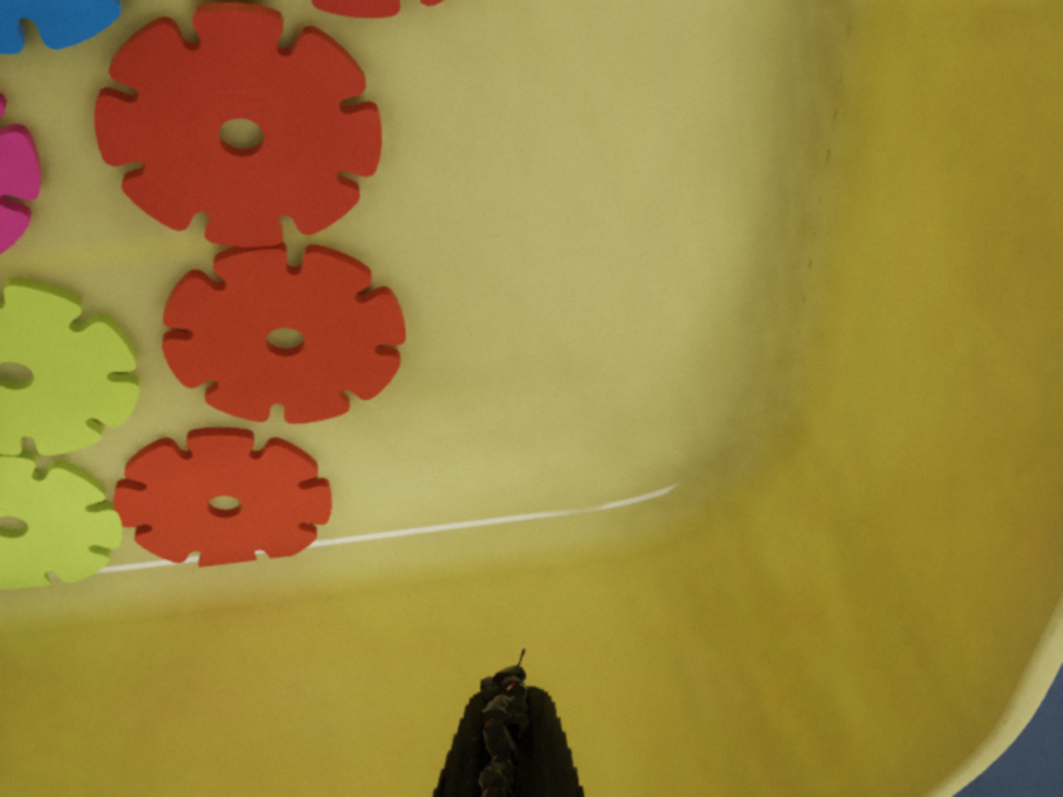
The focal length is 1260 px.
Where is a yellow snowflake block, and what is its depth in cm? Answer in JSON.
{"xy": [60, 375], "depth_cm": 17.4}
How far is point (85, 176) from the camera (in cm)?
15.4
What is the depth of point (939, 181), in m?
0.139
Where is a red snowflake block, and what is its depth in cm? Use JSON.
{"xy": [164, 493], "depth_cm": 19.5}
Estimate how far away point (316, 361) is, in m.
0.178
